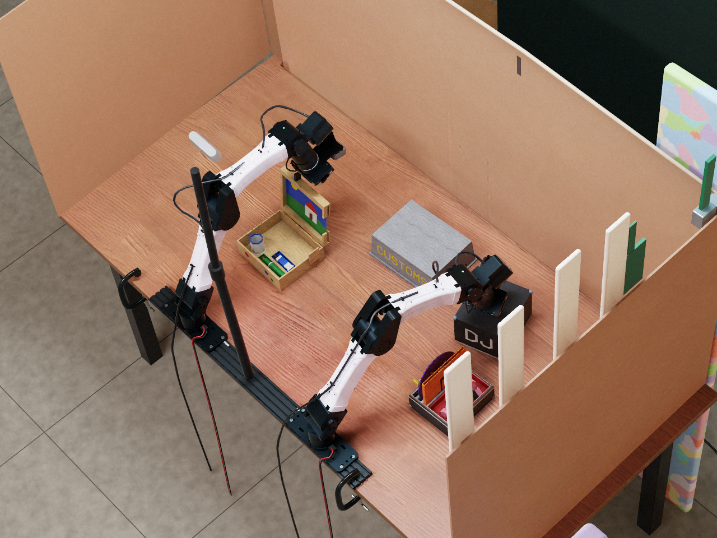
Estimate depth: the paint box @ (292, 242). (Unit: metres) Use a full sentence.
In this image, the depth of the paint box @ (292, 242) is roughly 4.4 metres.

how much deeper in the frame is the surface at (280, 165) than the surface at (615, 235)
(Unit: metres) Use a full sentence.
Subtracting the depth of the surface at (615, 235) from that of the surface at (280, 165) gives 1.4 metres.

Give an estimate of the distance between the surface at (76, 120) and the paint box @ (292, 242). (Unit: metres) Use a full sentence.
As the crow flies, the surface at (76, 120) to the paint box @ (292, 242) is 0.7 metres.

I'd like the distance from the camera to the surface at (124, 13). (Unit: metres) Use a full sentence.
Along the camera's viewing axis, the surface at (124, 13) is 4.2 metres out.

Estimate the camera's range to the surface at (704, 17). (Unit: metres) Use a full sentence.
Seen from the camera, the surface at (704, 17) lies at a depth of 3.9 metres.

So how far is the surface at (409, 251) from the surface at (615, 235) in metres? Use a full sentence.
The real-world distance between the surface at (409, 251) and the surface at (615, 235) is approximately 1.2 metres.

